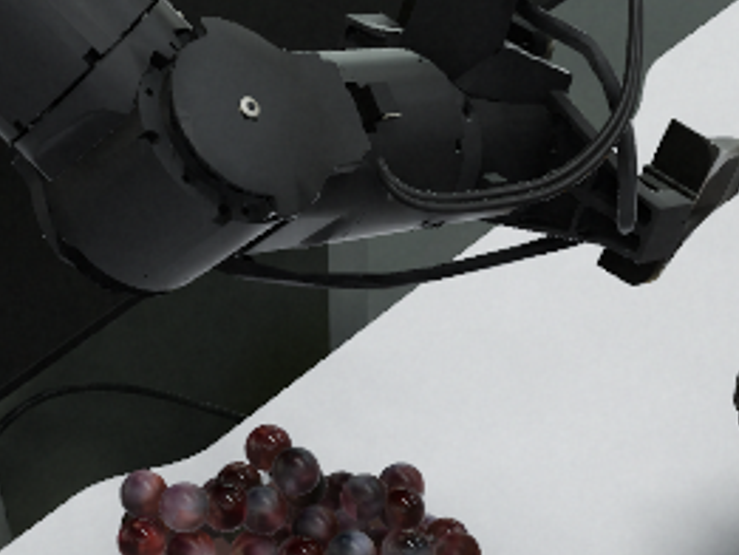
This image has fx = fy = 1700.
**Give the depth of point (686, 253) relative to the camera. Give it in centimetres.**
84.6 cm.

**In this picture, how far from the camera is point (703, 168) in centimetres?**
54.2 cm.

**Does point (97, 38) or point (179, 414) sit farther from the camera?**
Point (179, 414).

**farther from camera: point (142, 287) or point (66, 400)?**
Point (66, 400).

